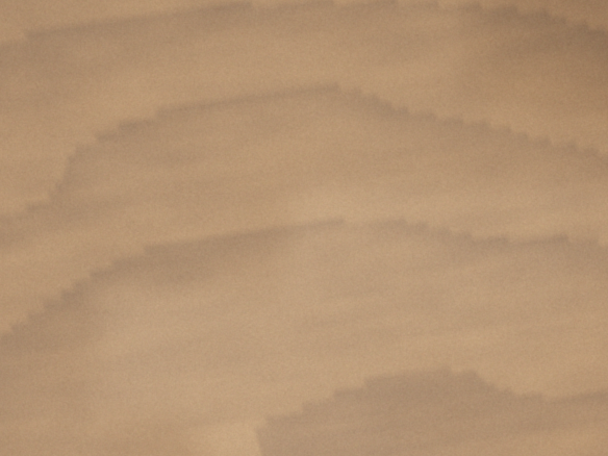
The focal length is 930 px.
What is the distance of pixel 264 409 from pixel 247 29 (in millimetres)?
19

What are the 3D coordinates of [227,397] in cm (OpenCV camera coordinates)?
(-0.4, 0.9, 4.7)

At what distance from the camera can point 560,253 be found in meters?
0.048

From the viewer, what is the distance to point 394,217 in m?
0.047

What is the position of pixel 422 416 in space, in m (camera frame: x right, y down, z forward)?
(0.006, 0.010, 0.048)

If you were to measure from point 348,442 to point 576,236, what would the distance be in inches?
0.62

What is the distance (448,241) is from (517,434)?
0.42 inches

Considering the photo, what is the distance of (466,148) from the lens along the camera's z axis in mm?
47

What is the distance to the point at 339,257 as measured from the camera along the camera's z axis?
4.7cm

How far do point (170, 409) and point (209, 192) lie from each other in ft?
0.037

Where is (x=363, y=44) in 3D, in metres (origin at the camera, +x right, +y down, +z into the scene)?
(0.003, -0.009, 0.047)

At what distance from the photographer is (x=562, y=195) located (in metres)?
0.048

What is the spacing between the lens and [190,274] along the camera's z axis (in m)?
0.047

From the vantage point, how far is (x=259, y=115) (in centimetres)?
4.6

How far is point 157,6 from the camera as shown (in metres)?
0.046

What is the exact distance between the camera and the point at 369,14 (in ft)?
0.152
